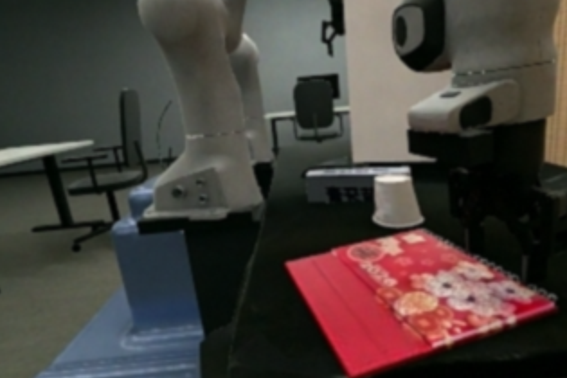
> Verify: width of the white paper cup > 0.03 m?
yes
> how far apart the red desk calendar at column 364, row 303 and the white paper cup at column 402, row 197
0.235 m
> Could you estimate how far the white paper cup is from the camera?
0.552 m
